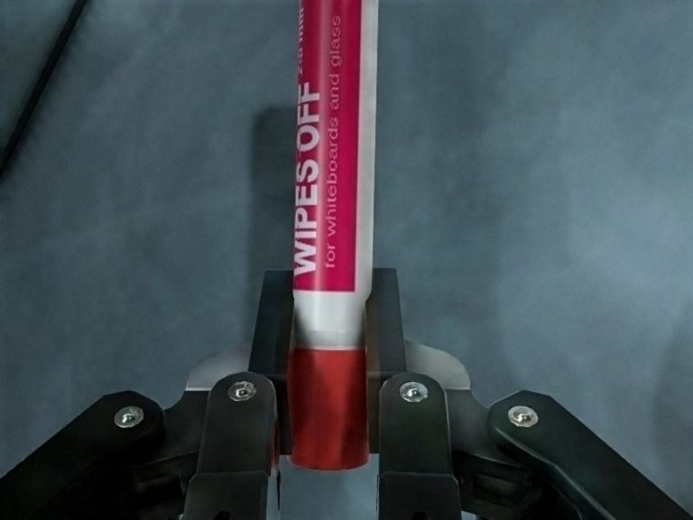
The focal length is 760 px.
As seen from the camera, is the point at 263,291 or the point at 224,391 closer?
the point at 224,391

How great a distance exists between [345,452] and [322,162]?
60 mm

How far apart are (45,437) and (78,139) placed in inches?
3.66

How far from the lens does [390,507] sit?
10.9 cm

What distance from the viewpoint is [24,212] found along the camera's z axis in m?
0.237

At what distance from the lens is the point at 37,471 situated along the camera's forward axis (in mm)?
119

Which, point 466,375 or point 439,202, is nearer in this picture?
point 466,375

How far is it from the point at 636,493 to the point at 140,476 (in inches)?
3.15

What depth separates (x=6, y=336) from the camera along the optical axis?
23.8cm

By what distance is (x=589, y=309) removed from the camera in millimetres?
235

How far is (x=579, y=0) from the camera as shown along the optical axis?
8.86 inches

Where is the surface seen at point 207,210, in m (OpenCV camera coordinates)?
(-0.042, -0.015, 0.231)

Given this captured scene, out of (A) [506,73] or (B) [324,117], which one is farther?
(A) [506,73]

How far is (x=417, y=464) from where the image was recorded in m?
0.120

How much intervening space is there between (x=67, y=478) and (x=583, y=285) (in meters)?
0.166

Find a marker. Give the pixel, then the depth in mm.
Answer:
(326, 37), 157 mm

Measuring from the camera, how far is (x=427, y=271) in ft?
0.763

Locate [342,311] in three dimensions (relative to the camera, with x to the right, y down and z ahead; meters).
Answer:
(-0.001, 0.011, 0.157)
